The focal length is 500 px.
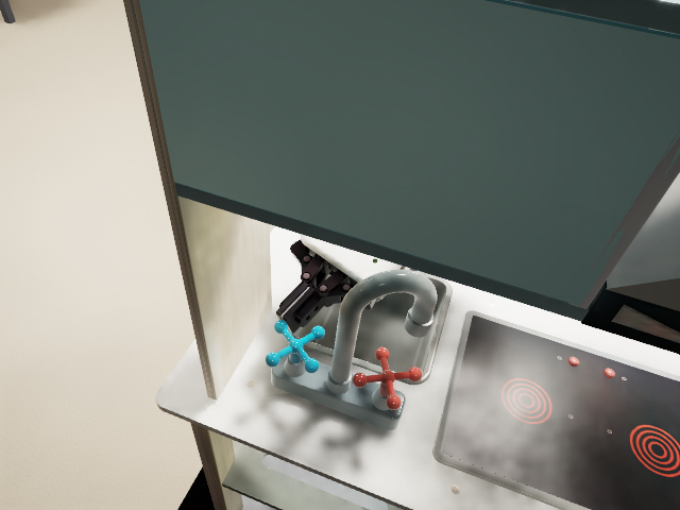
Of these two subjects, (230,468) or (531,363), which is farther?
(230,468)

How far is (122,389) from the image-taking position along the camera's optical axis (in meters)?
1.338

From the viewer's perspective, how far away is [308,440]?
1.485ft

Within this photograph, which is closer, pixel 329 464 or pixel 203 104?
pixel 203 104

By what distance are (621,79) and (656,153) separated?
33mm

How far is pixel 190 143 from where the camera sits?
10.57 inches

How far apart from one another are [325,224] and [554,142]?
0.122 meters

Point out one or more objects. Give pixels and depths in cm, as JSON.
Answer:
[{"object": "red faucet handle", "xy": [384, 378], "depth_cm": 43.4}, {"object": "blue faucet handle", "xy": [282, 326], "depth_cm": 46.0}, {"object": "faucet spout", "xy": [423, 306], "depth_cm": 39.9}]

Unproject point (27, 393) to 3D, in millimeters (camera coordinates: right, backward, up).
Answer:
(-815, -1309, -361)

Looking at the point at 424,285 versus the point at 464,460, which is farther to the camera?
the point at 464,460

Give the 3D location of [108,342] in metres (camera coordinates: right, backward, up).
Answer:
(-0.661, -1.438, -0.251)

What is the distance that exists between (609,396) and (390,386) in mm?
242

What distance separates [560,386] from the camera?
20.05 inches

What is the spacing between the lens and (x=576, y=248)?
8.96 inches

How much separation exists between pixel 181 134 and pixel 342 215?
0.096 meters

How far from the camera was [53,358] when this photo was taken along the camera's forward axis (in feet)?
4.552

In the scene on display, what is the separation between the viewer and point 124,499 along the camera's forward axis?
1.146m

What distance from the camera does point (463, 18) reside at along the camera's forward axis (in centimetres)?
18.1
